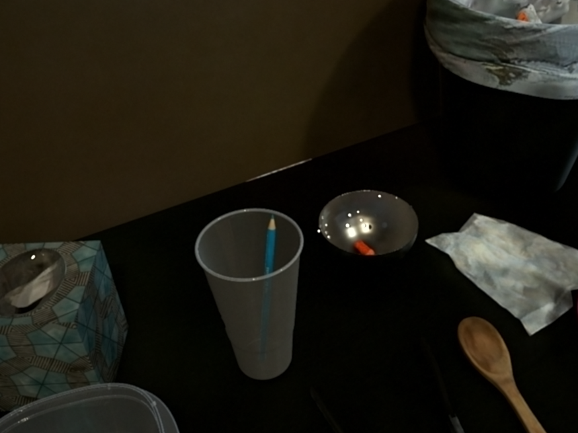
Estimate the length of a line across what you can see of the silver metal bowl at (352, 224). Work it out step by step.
Real span ≈ 12.4 cm
Edges: (318, 230), (417, 230)
Span in pixels = 417 - 318 = 99 px
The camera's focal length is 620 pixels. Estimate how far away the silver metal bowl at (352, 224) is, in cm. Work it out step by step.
Depth = focal length * real span / span in pixels = 620 * 12.4 / 99 = 77.7 cm
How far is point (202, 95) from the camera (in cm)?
81.5
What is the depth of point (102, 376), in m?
0.627
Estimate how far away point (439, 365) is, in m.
0.676
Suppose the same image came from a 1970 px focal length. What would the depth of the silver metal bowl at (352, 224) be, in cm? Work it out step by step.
Depth = focal length * real span / span in pixels = 1970 * 12.4 / 99 = 246.7 cm
